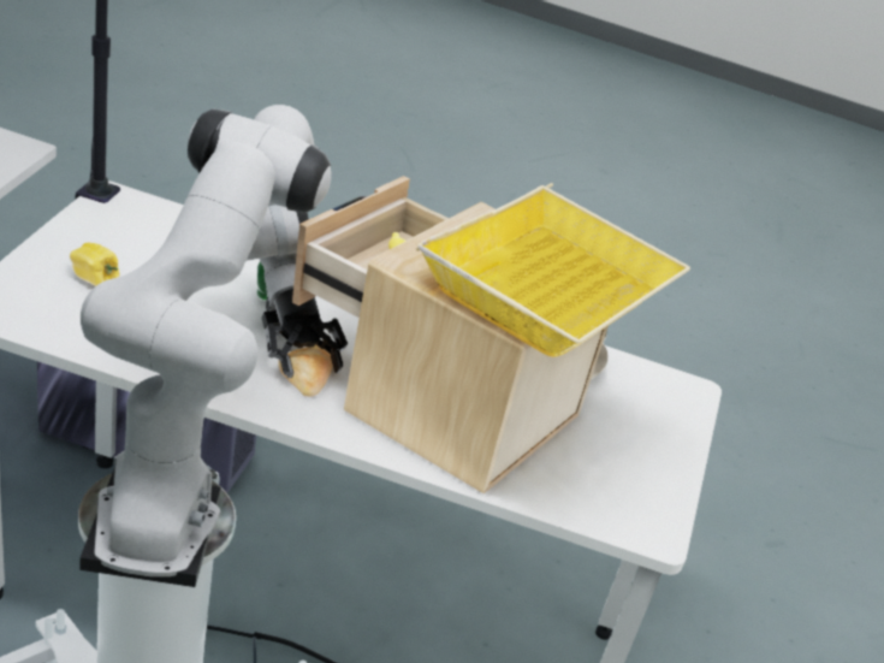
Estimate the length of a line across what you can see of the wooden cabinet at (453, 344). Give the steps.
Real size: about 57.2 cm
Opposite edges: (324, 212), (547, 441)
Size in the image = sqrt((547 - 324)^2 + (441 - 212)^2) = 320 px
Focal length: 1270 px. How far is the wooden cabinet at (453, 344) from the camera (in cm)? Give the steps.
Distance from the camera = focal length * real size / size in the image = 1270 * 57.2 / 320 = 227.0 cm
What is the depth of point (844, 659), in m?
3.24
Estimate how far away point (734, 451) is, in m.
3.81
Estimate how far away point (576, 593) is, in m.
3.19
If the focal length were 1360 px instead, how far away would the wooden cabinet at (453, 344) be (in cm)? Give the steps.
Distance from the camera = focal length * real size / size in the image = 1360 * 57.2 / 320 = 243.1 cm
